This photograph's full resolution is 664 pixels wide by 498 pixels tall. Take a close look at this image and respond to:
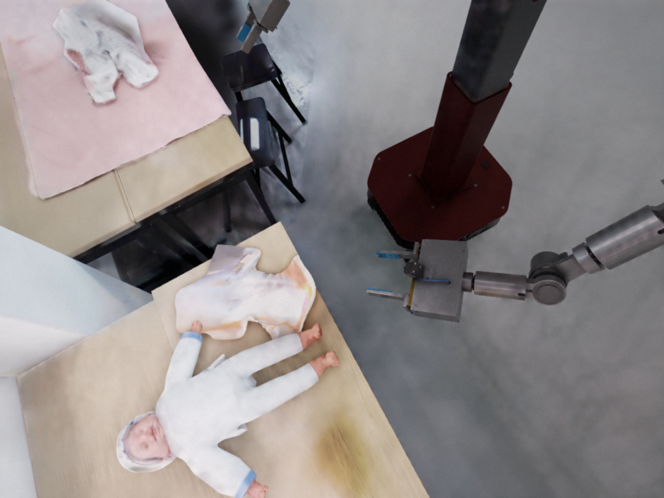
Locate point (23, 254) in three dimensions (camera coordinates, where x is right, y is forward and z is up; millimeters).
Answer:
(-749, 887, -13)

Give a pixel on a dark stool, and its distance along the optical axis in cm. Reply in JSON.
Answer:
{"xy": [262, 159], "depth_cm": 152.7}

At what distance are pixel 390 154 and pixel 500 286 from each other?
3.606 feet

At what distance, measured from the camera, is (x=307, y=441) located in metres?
0.836

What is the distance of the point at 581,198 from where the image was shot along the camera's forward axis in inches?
70.69

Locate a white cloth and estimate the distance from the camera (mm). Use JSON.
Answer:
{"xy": [252, 297], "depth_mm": 959}

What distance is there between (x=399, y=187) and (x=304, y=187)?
0.597m

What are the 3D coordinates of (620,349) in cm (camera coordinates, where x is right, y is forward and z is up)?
(121.2, 153.7, -42.1)

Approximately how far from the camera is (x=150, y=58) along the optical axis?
1.343m

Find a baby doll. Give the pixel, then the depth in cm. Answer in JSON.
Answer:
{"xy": [185, 412], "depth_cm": 77.9}

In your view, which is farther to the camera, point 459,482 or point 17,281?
point 459,482

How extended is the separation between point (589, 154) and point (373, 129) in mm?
1117

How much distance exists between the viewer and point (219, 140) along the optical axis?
1184 mm

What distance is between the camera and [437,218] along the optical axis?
148.2 cm

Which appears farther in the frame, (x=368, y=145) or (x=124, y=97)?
(x=368, y=145)

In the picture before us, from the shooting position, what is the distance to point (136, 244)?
1.912 metres

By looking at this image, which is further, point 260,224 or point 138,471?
point 260,224

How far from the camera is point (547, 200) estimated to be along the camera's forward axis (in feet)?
5.933

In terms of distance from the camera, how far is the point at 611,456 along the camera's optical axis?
140.2 cm

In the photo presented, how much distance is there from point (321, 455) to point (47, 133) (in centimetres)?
134.4
